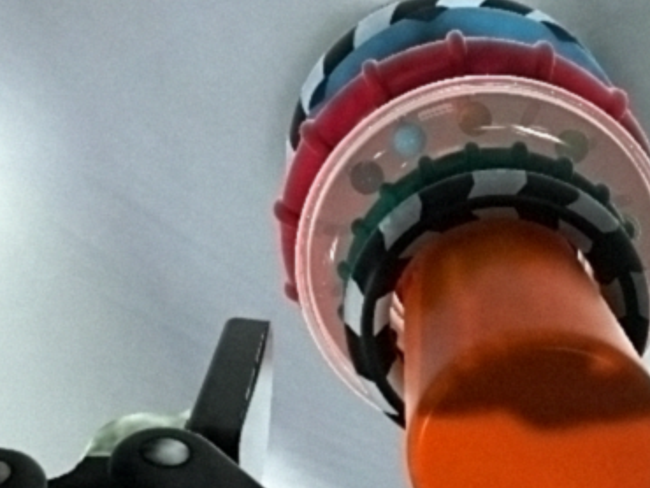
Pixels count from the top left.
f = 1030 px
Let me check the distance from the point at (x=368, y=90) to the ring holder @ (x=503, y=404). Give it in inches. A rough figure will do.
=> 4 inches
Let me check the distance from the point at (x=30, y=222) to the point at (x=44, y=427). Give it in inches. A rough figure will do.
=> 3 inches
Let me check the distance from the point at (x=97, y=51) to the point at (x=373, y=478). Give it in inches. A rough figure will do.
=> 7 inches
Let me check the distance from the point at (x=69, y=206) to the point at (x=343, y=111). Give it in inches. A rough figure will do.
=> 6 inches
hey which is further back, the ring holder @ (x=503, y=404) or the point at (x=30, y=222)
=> The point at (x=30, y=222)
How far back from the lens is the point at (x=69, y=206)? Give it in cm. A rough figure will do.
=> 35 centimetres
